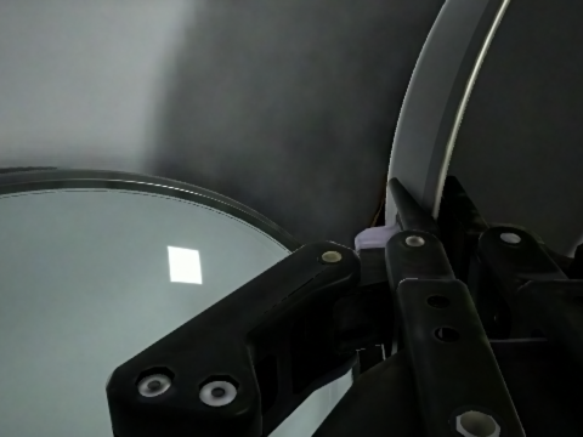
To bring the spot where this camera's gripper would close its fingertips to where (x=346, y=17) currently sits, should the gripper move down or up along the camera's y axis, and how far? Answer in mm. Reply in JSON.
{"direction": "up", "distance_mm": 59}

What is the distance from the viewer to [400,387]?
0.296 ft

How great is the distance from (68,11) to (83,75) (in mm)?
15

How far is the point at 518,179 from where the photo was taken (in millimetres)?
227

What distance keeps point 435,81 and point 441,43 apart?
0.012m

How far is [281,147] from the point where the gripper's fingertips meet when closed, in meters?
0.047

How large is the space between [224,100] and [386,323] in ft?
0.271

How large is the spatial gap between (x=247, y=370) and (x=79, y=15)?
0.099m

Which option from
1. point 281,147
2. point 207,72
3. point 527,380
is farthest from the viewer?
point 281,147

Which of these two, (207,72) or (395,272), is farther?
(207,72)

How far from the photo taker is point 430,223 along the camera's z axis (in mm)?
139

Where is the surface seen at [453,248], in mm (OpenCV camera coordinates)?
(39, 7, 145)

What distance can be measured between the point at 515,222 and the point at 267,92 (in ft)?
0.387

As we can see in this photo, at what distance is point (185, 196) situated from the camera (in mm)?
163

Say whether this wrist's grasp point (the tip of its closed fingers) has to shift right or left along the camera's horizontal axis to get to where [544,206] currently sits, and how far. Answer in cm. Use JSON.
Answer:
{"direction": "right", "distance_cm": 6.7}

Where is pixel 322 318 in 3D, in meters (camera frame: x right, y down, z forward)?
(0.006, 0.020, 0.123)

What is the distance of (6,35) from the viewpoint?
13.7 centimetres

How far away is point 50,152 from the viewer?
0.152 meters

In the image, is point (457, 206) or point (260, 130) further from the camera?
point (260, 130)

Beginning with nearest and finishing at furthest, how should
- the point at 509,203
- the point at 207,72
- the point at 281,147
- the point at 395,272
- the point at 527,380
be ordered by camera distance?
1. the point at 527,380
2. the point at 395,272
3. the point at 207,72
4. the point at 281,147
5. the point at 509,203

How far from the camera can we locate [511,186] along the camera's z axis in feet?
0.741

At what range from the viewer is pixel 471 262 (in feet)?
0.448

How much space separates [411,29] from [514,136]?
0.177 ft

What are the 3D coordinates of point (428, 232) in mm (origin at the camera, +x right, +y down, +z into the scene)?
(31, 3, 136)

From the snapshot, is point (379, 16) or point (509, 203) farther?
point (509, 203)

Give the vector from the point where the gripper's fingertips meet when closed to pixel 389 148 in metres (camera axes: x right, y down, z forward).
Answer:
(-0.002, -0.022, 0.042)

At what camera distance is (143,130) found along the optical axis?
0.163 metres
